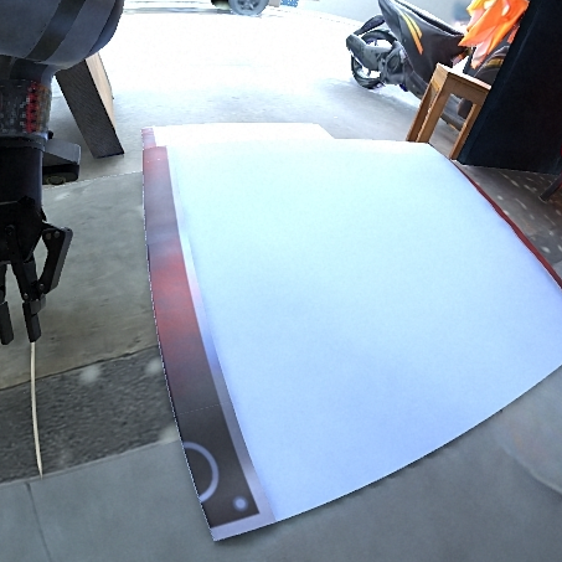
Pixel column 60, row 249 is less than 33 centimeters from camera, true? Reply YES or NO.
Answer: YES
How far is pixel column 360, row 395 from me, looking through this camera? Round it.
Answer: around 34 centimeters
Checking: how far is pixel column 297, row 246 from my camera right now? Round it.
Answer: around 48 centimeters
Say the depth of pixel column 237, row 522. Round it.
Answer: around 23 centimeters
